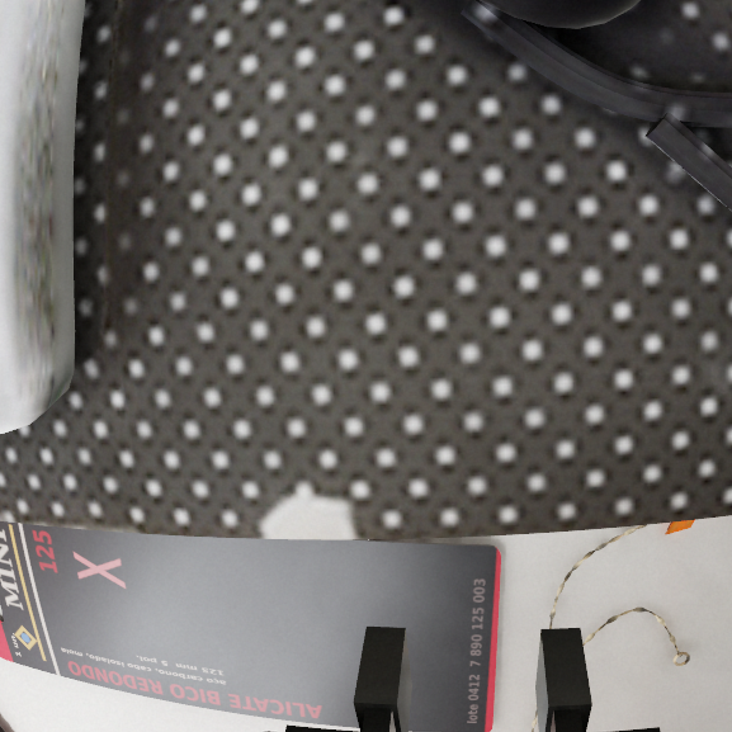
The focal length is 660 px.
If I'm looking through this camera, how far away is the surface at <104, 259>? I need it in m. Answer: ~0.081m
Kindly provide the distance between the surface at <81, 666> and the surface at <647, 390>. I need it in m. Answer: ~0.229m
Does the surface at <385, 660> lie farther from the camera than the surface at <485, 534>? True or false? Answer: true
